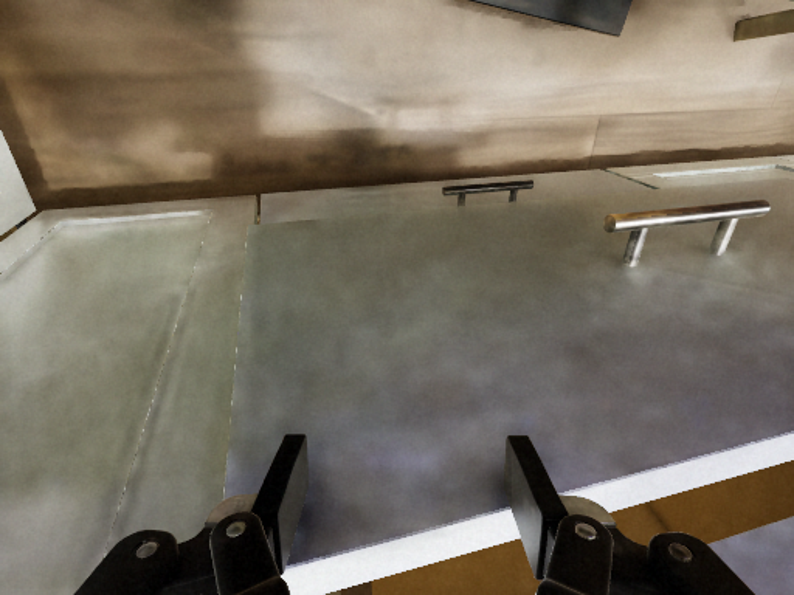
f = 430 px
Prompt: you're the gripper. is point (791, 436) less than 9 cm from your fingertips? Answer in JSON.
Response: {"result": false}

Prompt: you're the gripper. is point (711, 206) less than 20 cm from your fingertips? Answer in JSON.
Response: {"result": false}

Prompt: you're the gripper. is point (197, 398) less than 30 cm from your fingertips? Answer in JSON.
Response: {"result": true}

